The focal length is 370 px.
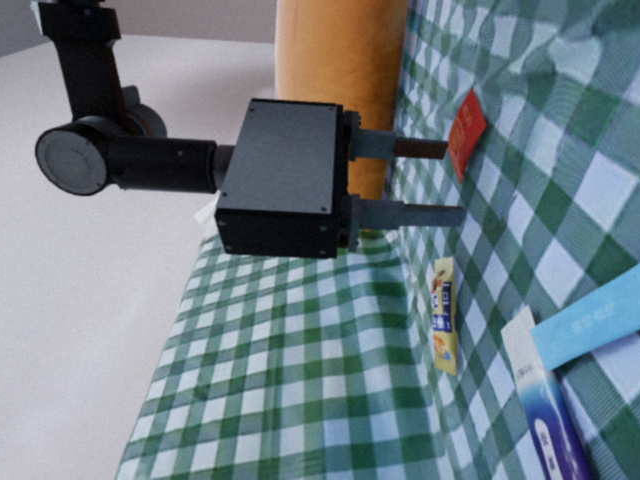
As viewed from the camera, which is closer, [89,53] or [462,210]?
[462,210]

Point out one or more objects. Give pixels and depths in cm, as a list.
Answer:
- small red square packet (467, 123): 32.5 cm
- light blue stick sachet (630, 308): 15.4 cm
- yellow wrapped snack (444, 346): 35.7 cm

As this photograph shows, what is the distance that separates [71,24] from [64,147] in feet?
0.289

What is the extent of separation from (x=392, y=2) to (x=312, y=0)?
15.4cm

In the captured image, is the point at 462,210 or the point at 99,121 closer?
the point at 462,210

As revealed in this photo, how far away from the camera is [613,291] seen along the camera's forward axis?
0.534ft

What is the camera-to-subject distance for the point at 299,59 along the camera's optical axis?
0.667 meters

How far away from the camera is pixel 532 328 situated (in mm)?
219

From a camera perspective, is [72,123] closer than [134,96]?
Yes

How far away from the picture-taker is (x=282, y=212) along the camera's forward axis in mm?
250

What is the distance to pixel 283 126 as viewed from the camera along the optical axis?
311mm

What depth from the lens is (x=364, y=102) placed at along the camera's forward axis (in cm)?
58.2

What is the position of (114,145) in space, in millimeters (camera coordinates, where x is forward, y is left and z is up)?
(293, 155, 72)

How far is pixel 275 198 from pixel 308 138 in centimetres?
7.2

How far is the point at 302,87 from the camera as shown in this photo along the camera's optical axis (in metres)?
0.683

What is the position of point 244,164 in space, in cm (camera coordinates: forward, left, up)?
(28.0, 5.5, 5.6)

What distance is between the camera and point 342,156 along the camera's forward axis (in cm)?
30.1

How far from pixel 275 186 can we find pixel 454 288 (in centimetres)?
20.9
